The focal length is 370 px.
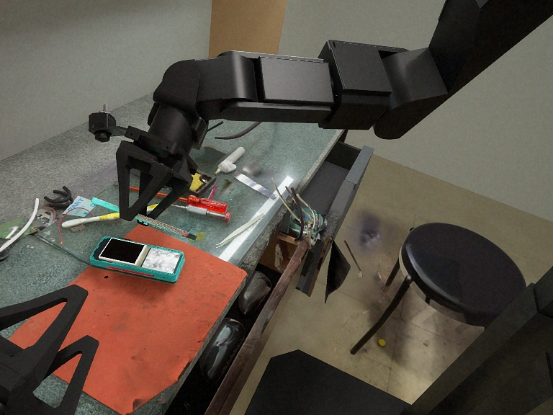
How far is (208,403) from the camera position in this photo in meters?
0.564

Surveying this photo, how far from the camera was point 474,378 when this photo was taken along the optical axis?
0.472m

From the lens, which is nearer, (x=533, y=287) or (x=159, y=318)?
(x=533, y=287)

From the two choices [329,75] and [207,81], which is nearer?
[207,81]

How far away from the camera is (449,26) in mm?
475

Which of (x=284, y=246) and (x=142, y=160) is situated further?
(x=284, y=246)

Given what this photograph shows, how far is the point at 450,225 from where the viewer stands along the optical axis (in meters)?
1.239

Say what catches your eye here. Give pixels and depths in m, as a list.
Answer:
- black stool (470, 282): 1.048 m
- black screen (132, 253): 0.543 m
- red handled screwdriver (218, 207): 0.660 m

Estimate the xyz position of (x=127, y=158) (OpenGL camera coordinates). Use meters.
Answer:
(-0.170, 0.056, -0.423)

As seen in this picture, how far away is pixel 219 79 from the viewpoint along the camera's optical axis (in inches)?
17.95

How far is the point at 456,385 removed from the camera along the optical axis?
0.494 meters

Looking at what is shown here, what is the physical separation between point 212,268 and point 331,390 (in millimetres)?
630

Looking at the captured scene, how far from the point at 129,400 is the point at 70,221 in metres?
0.303

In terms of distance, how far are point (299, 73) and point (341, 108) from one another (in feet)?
0.238

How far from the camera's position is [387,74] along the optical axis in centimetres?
53.7

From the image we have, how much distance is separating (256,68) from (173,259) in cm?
29.6

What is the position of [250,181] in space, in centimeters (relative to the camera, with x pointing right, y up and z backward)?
(-5.4, 5.4, -76.4)

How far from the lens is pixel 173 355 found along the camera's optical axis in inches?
18.07
